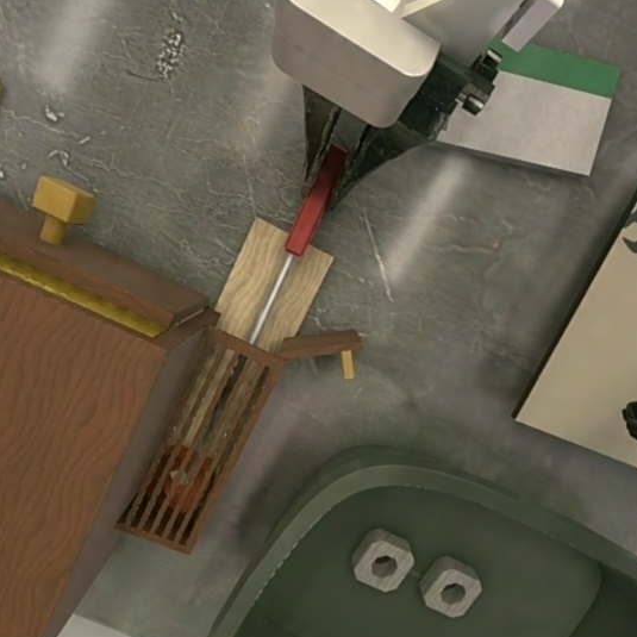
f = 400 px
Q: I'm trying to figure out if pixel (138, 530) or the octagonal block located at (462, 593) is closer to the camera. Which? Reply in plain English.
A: That would be pixel (138, 530).
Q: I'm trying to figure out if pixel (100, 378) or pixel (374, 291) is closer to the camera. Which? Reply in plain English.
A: That would be pixel (100, 378).
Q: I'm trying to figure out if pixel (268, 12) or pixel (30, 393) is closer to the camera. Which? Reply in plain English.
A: That would be pixel (30, 393).
